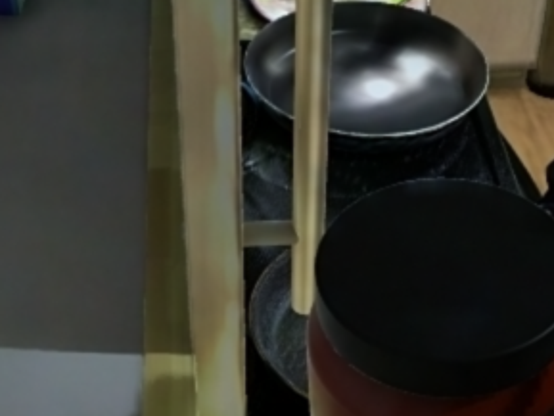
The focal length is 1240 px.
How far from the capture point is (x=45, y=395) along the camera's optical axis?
0.427 meters

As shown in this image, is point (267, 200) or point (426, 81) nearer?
point (267, 200)

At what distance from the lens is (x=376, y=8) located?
1.705m

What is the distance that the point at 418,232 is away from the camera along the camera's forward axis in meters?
0.312

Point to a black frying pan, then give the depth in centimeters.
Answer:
(401, 89), 162.1 centimeters

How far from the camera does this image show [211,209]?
0.398 m

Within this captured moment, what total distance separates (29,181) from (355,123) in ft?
3.497

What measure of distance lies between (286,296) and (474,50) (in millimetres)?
501

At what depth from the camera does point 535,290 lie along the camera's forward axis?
0.967ft

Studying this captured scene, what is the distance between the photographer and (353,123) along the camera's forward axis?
1560 millimetres

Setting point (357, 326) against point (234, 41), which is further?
point (234, 41)

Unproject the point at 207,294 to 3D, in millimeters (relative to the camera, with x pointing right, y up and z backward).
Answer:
(-23, -29, -422)

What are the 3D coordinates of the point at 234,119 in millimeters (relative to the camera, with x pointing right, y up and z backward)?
(-13, 27, -376)

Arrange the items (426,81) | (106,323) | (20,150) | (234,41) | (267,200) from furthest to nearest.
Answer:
(426,81) → (267,200) → (20,150) → (106,323) → (234,41)

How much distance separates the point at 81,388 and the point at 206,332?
0.047 metres

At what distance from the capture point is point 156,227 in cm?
49.4

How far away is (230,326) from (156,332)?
3.2cm

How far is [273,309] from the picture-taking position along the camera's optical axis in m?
1.291
